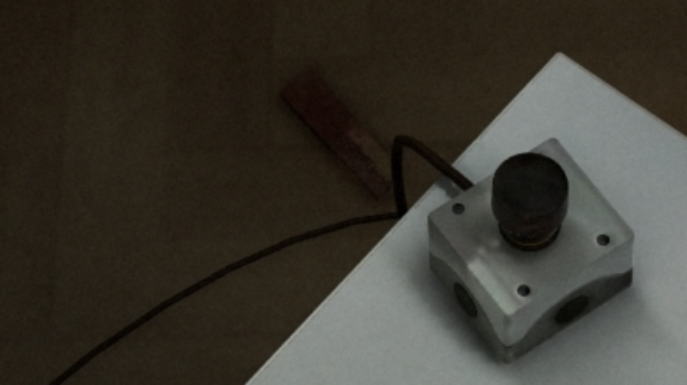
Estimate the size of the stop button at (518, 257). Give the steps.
Physical span ~ 9.6 cm
Edge pixels: (455, 302), (604, 198)
Span in pixels = sqrt((604 - 455)**2 + (302 - 198)**2) = 182 px
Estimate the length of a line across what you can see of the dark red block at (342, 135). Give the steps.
Physical span ~ 3.7 cm
Edge pixels: (328, 149), (358, 121)
Span in pixels = sqrt((358 - 328)**2 + (149 - 121)**2) = 41 px
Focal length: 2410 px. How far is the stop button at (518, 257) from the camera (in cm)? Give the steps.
Depth = focal length * physical span / span in pixels = 2410 * 9.6 / 182 = 127.1 cm
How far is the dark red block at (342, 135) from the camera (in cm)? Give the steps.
Depth = focal length * physical span / span in pixels = 2410 * 3.7 / 41 = 217.5 cm
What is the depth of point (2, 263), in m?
2.092
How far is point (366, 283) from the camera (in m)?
1.259
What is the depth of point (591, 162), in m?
1.291
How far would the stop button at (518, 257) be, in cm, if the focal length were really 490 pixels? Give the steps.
Depth = focal length * physical span / span in pixels = 490 * 9.6 / 182 = 25.8 cm
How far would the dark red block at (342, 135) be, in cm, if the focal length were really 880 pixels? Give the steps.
Depth = focal length * physical span / span in pixels = 880 * 3.7 / 41 = 79.4 cm
